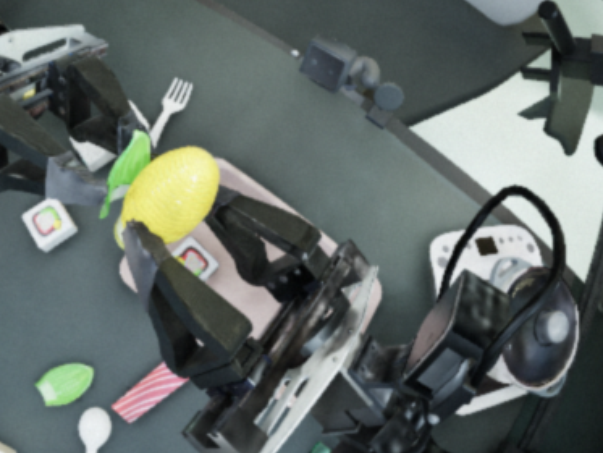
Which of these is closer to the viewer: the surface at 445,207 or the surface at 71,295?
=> the surface at 71,295
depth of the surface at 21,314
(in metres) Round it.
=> 0.37 meters
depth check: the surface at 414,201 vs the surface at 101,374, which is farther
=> the surface at 414,201
